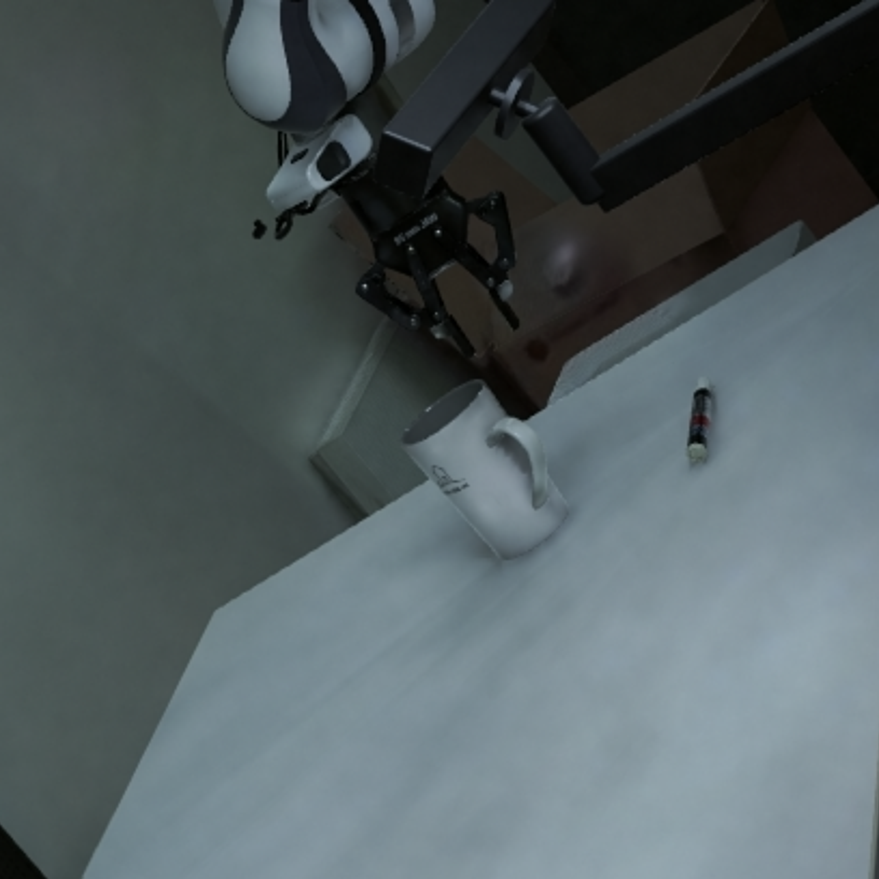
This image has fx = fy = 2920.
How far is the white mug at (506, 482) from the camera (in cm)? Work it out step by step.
Actual span ~ 14.7 cm
Opposite edges: (435, 402), (551, 533)
Span in the image = sqrt((551 - 435)**2 + (533 - 402)**2) = 175 px
Depth = focal length * actual span / span in the image = 2920 * 14.7 / 175 = 245.3 cm
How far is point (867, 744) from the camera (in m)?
1.671
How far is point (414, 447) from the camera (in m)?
2.333
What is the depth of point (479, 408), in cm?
232.0
